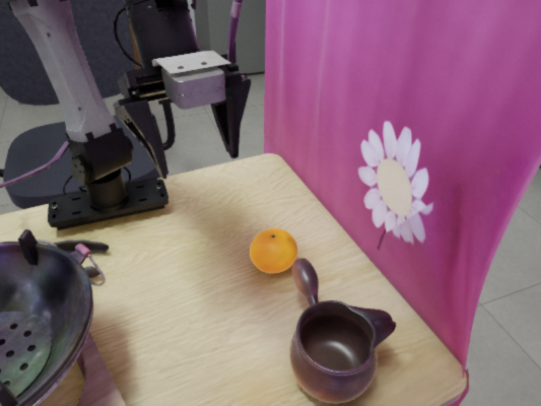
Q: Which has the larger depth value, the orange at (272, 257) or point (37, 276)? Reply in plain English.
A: Probably the orange at (272, 257).
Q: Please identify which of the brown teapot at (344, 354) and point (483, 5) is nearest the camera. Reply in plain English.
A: It's point (483, 5).
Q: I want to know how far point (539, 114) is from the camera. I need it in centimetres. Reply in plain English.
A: Roughly 33.6cm from the viewpoint.
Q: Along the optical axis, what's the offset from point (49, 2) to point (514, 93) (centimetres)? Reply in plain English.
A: Depth difference is -17.6cm.
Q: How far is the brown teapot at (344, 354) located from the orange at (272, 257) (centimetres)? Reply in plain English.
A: Somewhere around 17.1cm.
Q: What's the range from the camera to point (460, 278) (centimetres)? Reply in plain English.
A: Approximately 47.3cm.
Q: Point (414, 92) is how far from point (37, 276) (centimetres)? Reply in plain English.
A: 50.2cm or so.
